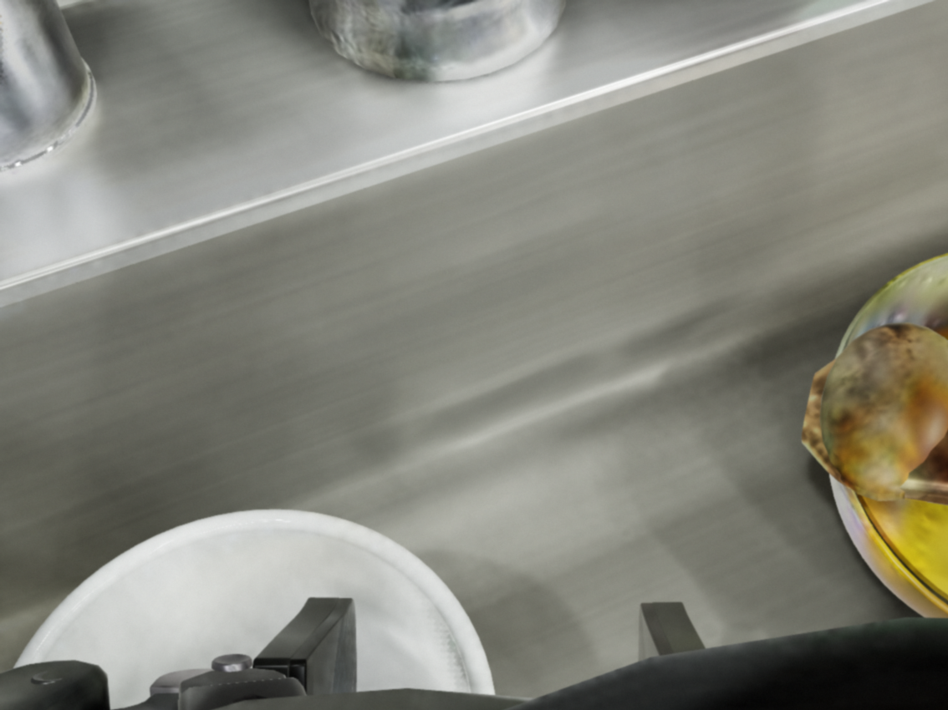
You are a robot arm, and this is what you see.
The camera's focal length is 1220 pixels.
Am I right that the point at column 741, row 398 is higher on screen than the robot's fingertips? Yep.
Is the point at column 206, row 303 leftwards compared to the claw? Yep
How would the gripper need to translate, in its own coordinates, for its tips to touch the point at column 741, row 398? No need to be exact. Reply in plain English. About 7 cm to the right, 3 cm up and 18 cm forward.
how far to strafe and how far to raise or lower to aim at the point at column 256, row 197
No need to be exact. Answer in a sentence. Correction is 5 cm to the left and 8 cm up.
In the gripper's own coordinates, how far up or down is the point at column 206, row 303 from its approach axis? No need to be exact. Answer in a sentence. It's 6 cm up.
